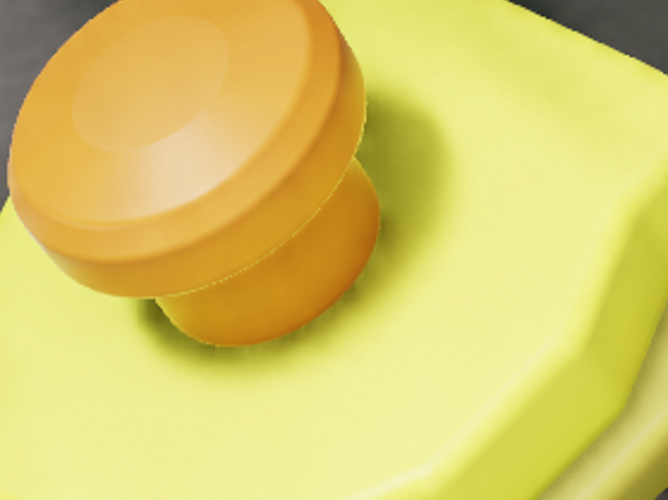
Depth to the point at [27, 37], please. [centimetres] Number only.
57.4
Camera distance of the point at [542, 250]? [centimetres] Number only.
44.6
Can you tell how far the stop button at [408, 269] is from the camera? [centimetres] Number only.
45.4
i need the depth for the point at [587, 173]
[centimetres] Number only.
45.1
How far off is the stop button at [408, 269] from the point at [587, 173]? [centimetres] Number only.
2.1
